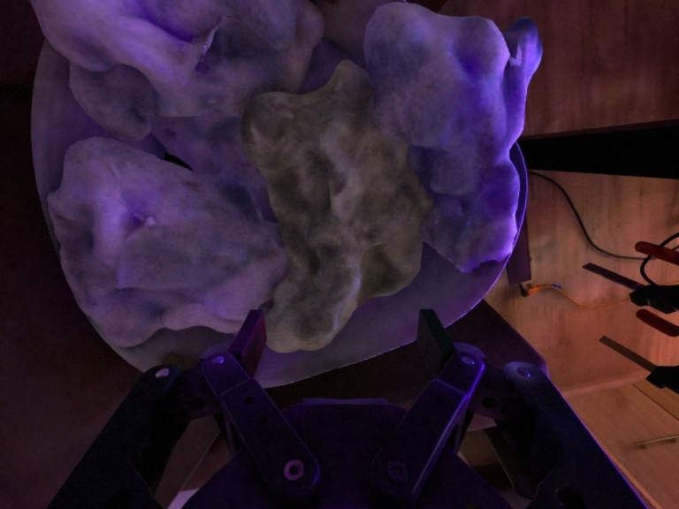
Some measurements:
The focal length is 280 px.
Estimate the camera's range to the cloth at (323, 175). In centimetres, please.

25.4 centimeters

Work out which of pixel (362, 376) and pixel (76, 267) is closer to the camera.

pixel (76, 267)

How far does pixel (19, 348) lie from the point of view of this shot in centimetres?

28.2 centimeters

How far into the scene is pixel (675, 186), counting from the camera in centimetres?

101.7 centimeters

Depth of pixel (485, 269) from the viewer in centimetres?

25.6 centimeters

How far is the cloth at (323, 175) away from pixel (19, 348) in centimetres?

35.3 centimeters

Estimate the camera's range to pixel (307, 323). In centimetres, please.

26.6 centimeters

